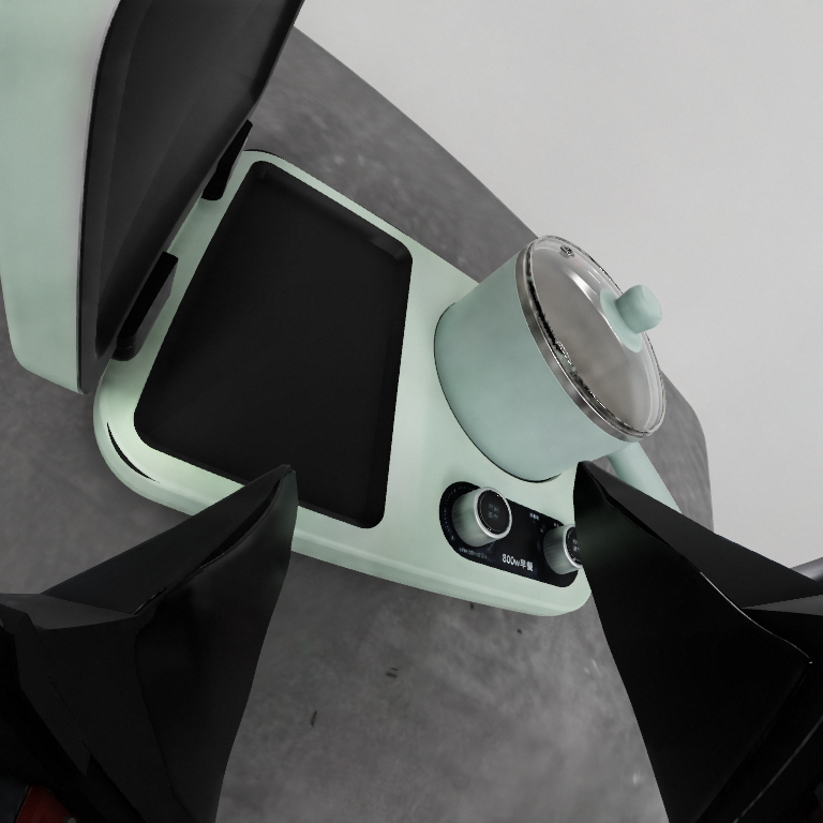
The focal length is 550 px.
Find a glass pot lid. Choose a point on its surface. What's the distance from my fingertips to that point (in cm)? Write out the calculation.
Where the fingertips would meet: pixel (436, 489), depth: about 11.1 cm
Glass pot lid: pixel (577, 293), depth: about 33.1 cm
Ahead = object depth - fingertip depth = 33.1 - 11.1 = 22.0 cm
Right of the fingertips: about 9.3 cm
Down from the fingertips: about -9.0 cm
Straight-line distance = sqrt(ahead^2 + right^2 + down^2) = sqrt(22.0^2 + 9.3^2 + (-9.0)^2) = 25.5 cm
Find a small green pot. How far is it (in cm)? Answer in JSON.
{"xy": [521, 374], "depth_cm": 32.4}
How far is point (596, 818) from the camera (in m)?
0.36
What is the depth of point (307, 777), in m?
0.25
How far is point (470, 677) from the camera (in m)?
0.35
